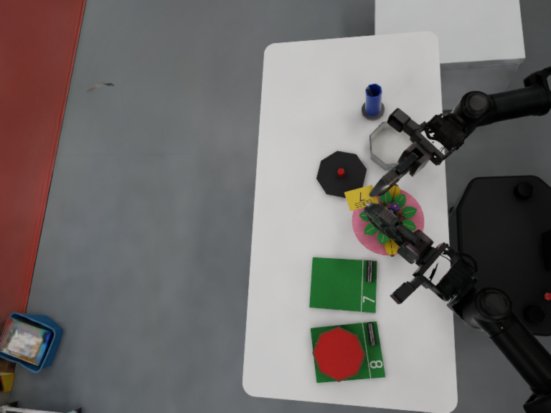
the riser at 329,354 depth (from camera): 3.9 ft
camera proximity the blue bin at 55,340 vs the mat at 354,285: the mat
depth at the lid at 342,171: 4.4 ft
